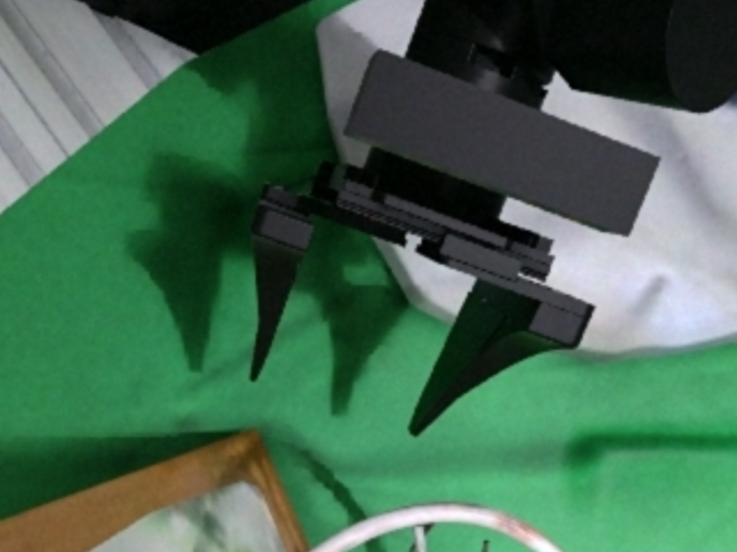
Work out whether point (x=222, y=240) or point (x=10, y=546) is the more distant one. point (x=222, y=240)
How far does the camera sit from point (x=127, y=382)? It's 52.5 cm away.
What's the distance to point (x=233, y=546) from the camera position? It's roughly 42.7 cm from the lens.
